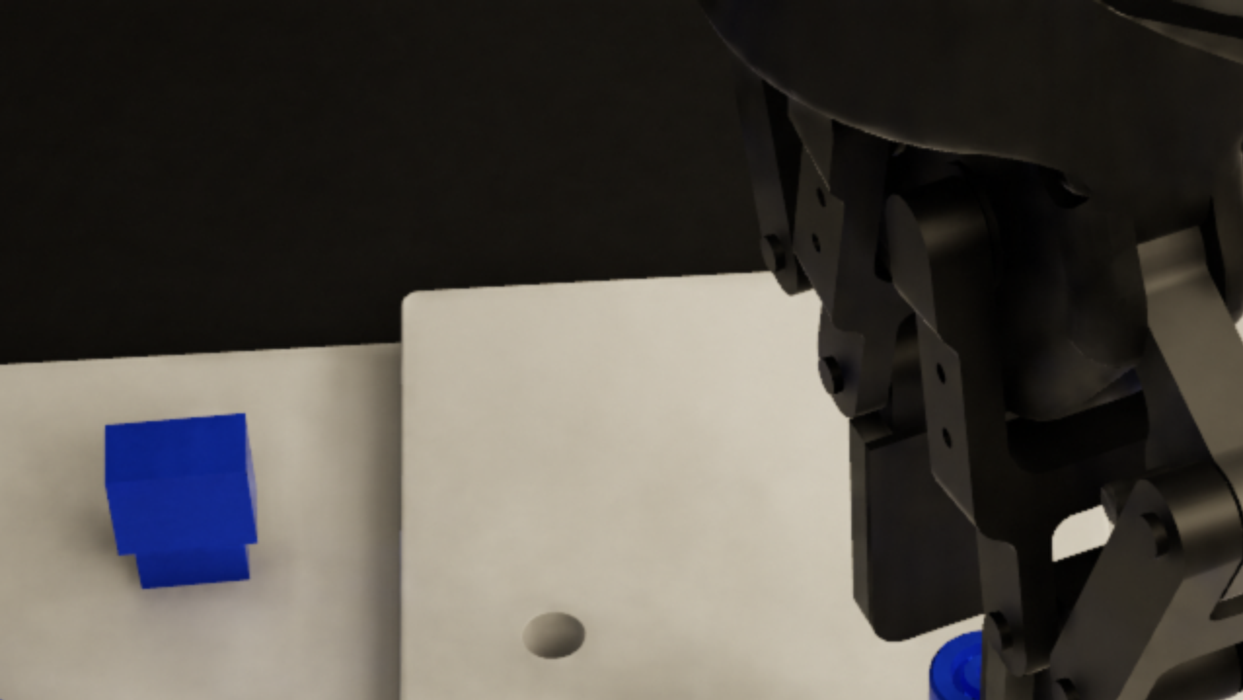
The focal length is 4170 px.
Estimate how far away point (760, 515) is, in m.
0.62
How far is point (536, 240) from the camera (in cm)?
69.6
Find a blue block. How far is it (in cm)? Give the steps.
Position in the image: (211, 517)
Endpoints: (109, 508), (256, 495)
Size in pixels = √((256 − 109)² + (508 − 495)²) = 148 px
Real size ≈ 2.2 cm
Distance = focal length × real size ÷ size in pixels = 4170 × 2.2 ÷ 148 = 62.0 cm
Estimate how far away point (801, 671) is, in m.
0.60
